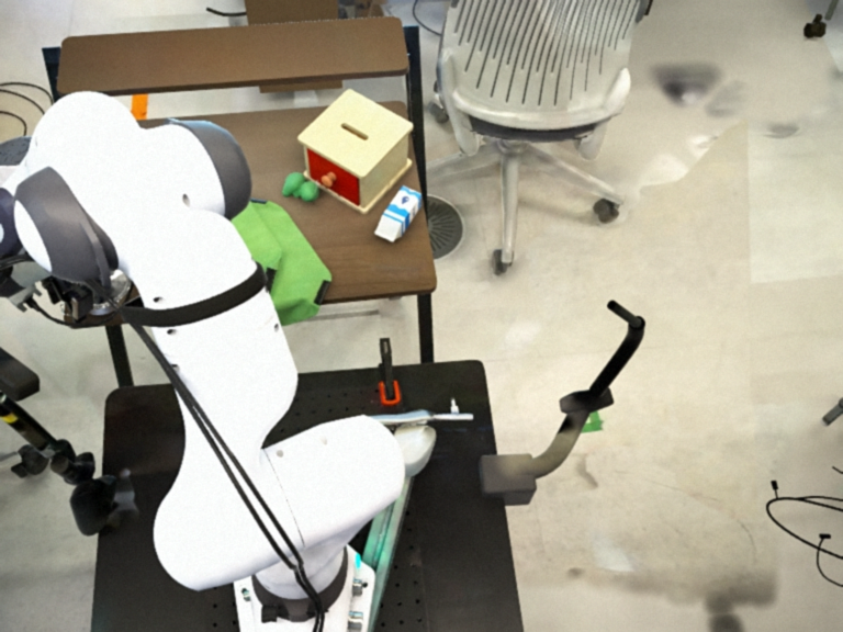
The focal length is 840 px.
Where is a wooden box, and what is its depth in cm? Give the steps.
Location: (344, 156)
Edges: (312, 123), (401, 177)
Span in pixels = sqrt((401 - 312)**2 + (177 - 123)**2) = 104 px
Real span ~ 19.4 cm
Depth = focal length * real span / span in pixels = 840 * 19.4 / 104 = 156.7 cm
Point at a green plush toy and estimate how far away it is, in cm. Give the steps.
Location: (295, 180)
Edges: (284, 183), (319, 191)
Span in pixels = sqrt((319 - 284)**2 + (191 - 183)**2) = 36 px
Real span ~ 6.5 cm
Depth = focal length * real span / span in pixels = 840 * 6.5 / 36 = 151.7 cm
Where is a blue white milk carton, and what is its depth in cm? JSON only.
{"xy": [409, 201], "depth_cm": 150.1}
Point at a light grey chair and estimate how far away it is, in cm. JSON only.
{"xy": [538, 60], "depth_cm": 184.6}
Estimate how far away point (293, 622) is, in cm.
100.3
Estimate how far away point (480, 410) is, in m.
1.335
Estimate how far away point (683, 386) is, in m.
2.174
